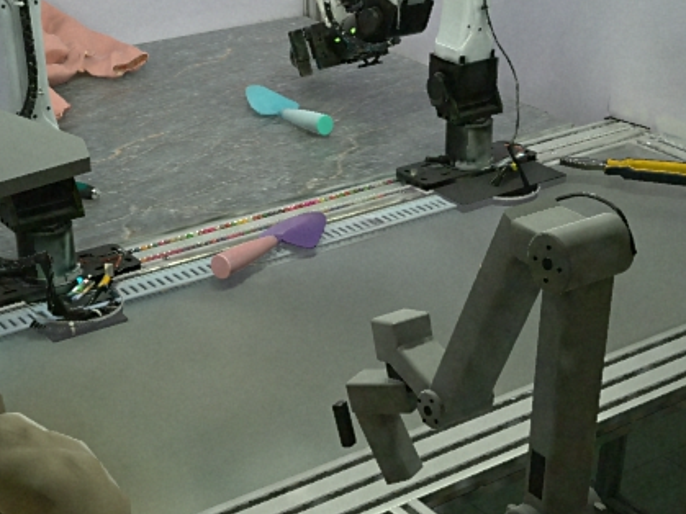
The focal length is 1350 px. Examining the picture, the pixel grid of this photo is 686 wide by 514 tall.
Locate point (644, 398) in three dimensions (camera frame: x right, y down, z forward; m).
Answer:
(0.291, 0.136, 1.290)

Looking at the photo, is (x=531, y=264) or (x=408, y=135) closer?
(x=531, y=264)

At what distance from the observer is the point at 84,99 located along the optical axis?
6.814 ft

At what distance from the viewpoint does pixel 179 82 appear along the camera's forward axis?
215.1cm

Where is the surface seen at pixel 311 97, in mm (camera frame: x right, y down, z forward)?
(-47, -241, 2092)

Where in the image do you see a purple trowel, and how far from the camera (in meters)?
[313, 229], 1.616 meters

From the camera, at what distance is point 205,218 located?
1.670 meters

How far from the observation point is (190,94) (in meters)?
2.101

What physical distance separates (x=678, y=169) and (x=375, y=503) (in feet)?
2.780

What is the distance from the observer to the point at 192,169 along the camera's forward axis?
1.820m

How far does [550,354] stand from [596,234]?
0.080 metres

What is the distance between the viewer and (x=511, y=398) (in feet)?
4.227

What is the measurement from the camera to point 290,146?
1.901 metres

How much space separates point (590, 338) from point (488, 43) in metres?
0.998

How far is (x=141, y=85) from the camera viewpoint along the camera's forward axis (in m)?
2.135

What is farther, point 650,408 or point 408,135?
point 408,135

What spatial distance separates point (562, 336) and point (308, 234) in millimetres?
816
